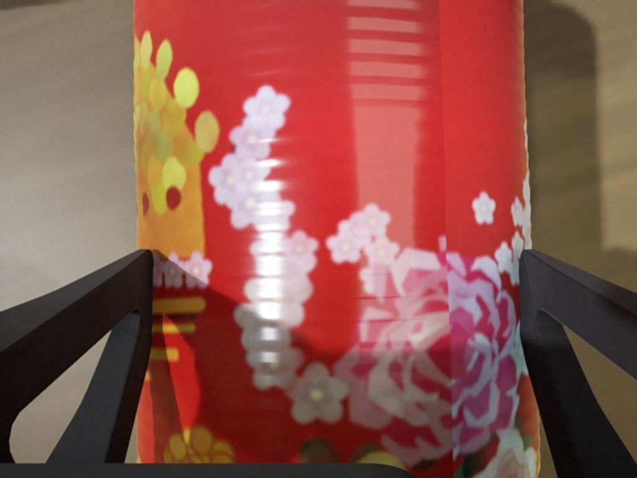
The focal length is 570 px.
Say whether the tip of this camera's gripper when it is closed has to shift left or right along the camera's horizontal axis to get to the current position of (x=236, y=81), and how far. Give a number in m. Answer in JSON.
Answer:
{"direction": "left", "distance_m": 0.021}

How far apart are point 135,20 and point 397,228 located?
3.42 inches

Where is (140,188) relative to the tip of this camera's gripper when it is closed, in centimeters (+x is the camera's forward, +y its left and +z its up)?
(0.7, 4.8, 2.0)

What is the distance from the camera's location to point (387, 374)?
0.365 feet

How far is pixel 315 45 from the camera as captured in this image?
11.2 centimetres

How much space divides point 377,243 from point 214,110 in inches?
1.71

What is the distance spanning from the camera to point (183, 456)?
12.2cm

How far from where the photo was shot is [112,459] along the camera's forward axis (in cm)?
10.9

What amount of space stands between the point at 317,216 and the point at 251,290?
0.020 meters

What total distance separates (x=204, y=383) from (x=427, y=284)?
0.050 m

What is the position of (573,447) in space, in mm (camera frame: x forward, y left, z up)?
(107, -48, -39)

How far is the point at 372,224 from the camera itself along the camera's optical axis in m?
0.112

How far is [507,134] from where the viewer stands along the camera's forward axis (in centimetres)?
13.0

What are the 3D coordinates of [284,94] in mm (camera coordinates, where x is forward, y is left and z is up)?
(113, 7, 29)

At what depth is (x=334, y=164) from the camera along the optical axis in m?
0.112

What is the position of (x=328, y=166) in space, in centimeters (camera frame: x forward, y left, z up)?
(11.2, -0.2, 1.4)

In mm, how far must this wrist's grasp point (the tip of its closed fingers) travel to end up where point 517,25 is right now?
73

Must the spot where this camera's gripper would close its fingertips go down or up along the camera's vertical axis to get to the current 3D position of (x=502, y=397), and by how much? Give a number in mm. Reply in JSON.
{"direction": "down", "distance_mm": 27}

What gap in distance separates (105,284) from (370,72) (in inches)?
2.53

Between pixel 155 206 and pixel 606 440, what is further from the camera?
pixel 155 206

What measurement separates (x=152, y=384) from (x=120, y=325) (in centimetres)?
1.7

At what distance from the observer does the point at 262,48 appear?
4.50 inches

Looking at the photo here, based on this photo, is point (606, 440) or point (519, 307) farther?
point (519, 307)

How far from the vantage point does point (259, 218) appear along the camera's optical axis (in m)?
0.114
